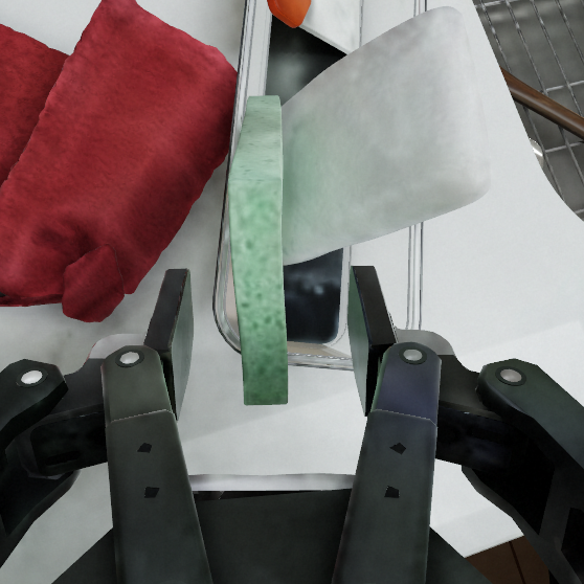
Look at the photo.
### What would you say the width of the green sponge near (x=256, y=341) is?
Looks like 1.3 cm.

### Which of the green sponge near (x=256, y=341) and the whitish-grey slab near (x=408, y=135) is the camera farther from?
I'd go with the whitish-grey slab.

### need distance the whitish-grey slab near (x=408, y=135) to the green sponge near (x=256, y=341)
Estimated: 8.4 cm.

